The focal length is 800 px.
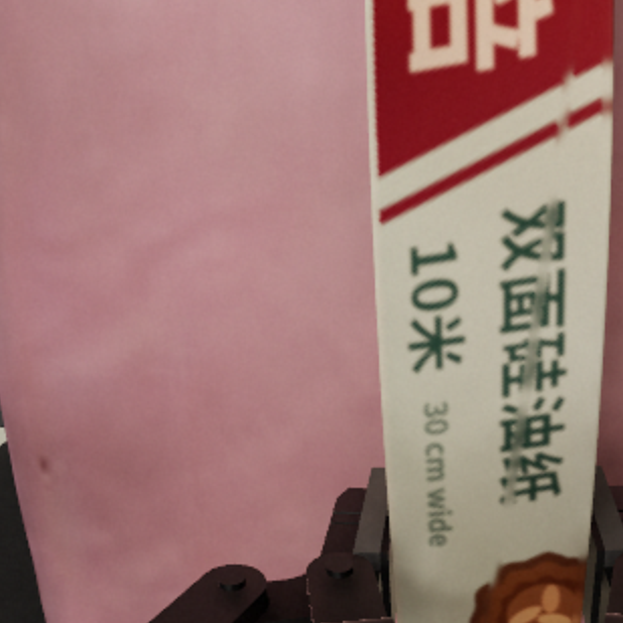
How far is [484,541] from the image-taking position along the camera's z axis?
14.7cm

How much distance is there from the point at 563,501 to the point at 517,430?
18 mm

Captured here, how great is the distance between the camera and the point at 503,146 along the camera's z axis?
122mm

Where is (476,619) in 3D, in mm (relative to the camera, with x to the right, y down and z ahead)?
(31, 64, 154)

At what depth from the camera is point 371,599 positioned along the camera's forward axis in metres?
0.132

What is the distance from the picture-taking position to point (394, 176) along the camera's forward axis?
0.416 feet

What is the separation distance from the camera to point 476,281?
0.427 ft

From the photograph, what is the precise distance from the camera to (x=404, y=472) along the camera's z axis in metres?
0.145

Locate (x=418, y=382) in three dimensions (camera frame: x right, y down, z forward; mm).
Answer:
(18, 12, 138)

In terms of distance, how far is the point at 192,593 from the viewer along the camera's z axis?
0.135 metres

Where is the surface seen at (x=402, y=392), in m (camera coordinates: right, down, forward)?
(0.015, 0.014, 0.139)

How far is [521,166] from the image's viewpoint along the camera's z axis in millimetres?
122

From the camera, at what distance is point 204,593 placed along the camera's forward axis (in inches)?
5.32
